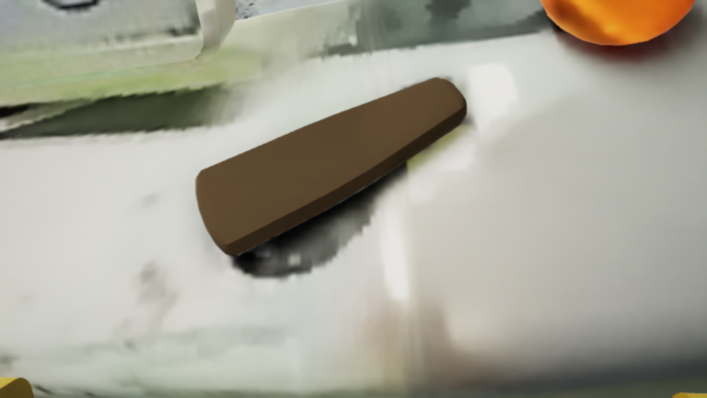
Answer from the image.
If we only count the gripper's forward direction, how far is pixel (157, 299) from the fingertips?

3 cm along the approach axis.

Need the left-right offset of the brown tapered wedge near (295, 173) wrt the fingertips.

That's 1 cm left.

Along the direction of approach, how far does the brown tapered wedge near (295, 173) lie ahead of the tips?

About 4 cm.

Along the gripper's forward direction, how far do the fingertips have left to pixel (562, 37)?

Pixel (562, 37): 8 cm.

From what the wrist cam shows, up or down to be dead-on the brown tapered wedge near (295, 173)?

I'd say up.

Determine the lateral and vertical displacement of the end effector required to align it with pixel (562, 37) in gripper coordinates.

Aligning the claw with pixel (562, 37) in gripper coordinates takes 5 cm right and 4 cm up.

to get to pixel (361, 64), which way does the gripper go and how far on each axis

Roughly 0 cm right, 3 cm up and 8 cm forward.

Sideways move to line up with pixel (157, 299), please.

Best guess: 4 cm left.

